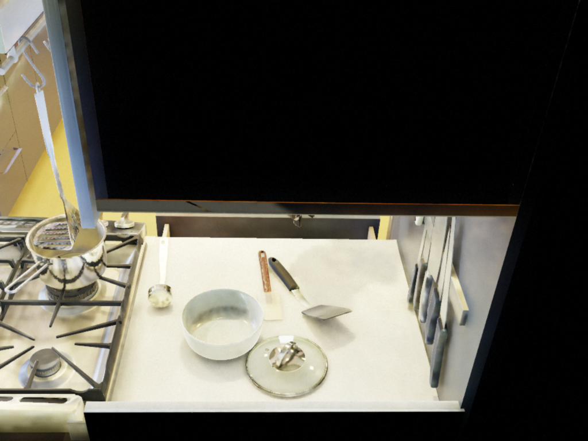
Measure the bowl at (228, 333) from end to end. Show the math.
Physical span ≈ 17.8 cm
Edge pixels: (181, 324), (262, 324)
Span in pixels = 262 − 181 = 81 px
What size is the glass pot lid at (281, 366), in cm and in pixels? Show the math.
Physical span ≈ 17.4 cm
Edge pixels: (245, 366), (327, 366)
Span in pixels = 327 − 245 = 82 px
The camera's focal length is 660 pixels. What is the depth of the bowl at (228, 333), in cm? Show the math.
Distance = focal length × physical span ÷ span in pixels = 660 × 17.8 ÷ 81 = 145.0 cm
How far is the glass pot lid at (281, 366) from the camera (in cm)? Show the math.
Distance = focal length × physical span ÷ span in pixels = 660 × 17.4 ÷ 82 = 140.0 cm
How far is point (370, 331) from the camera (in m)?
1.50
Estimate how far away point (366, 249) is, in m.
1.74
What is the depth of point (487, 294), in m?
1.07
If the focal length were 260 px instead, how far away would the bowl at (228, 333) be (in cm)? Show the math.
Distance = focal length × physical span ÷ span in pixels = 260 × 17.8 ÷ 81 = 57.1 cm
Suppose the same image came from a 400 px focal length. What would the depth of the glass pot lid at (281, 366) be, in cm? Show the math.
Distance = focal length × physical span ÷ span in pixels = 400 × 17.4 ÷ 82 = 84.9 cm
